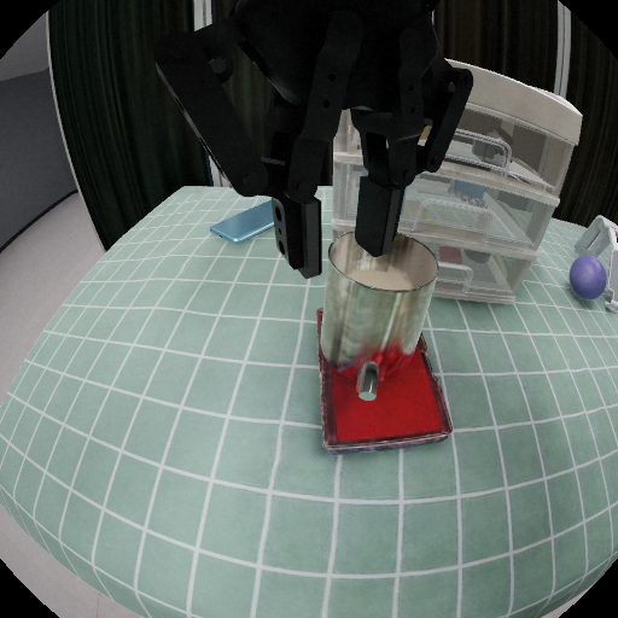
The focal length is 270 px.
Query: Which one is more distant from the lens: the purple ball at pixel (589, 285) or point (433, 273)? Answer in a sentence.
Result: When the purple ball at pixel (589, 285) and point (433, 273) are compared by camera distance, the farther is the purple ball at pixel (589, 285).
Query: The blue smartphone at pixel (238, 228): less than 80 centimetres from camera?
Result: yes
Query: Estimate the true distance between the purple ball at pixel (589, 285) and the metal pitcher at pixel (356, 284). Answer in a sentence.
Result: The purple ball at pixel (589, 285) and the metal pitcher at pixel (356, 284) sit about 35.5 centimetres from each other.
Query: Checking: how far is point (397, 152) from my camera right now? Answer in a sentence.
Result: In this image, the depth of point (397, 152) is roughly 9.4 centimetres.
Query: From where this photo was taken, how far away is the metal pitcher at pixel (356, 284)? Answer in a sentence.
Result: The camera is separated from the metal pitcher at pixel (356, 284) by 13.1 centimetres.
